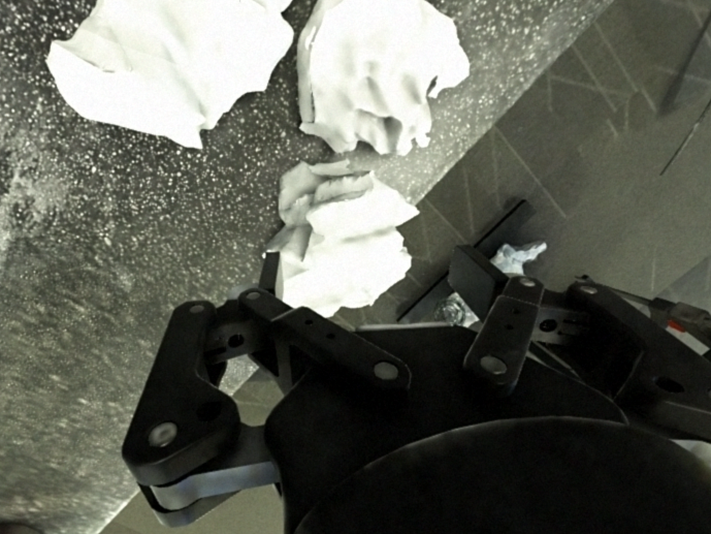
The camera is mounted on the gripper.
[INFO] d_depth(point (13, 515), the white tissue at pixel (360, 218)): 100 mm
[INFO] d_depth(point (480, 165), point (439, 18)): 969 mm
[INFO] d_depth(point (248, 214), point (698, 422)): 195 mm
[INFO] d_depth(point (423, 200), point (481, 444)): 1159 mm
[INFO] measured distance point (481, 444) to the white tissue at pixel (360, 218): 189 mm
